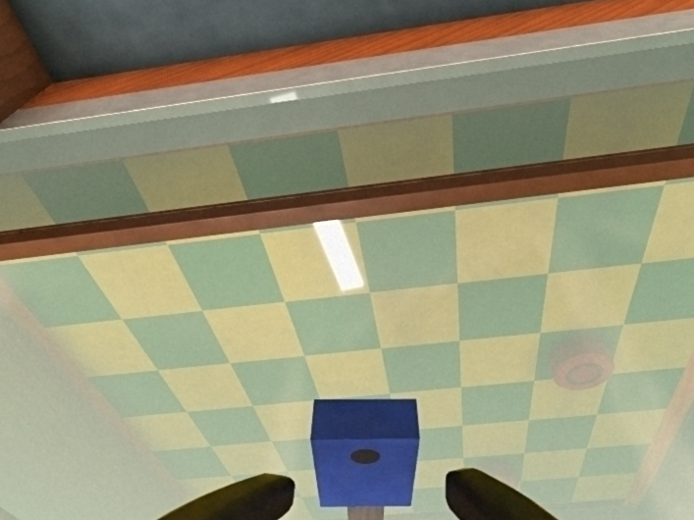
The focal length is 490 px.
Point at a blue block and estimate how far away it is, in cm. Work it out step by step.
Location: (384, 457)
Opposite edges: (314, 467), (415, 466)
Apparent size = sqrt((415 - 314)^2 + (467 - 466)^2) = 101 px
Physical size: about 2.8 cm
Distance from the camera = focal length * physical size / apparent size = 490 * 2.8 / 101 = 13.6 cm
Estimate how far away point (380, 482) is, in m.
0.139
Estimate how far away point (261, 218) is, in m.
0.093
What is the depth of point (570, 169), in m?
0.088
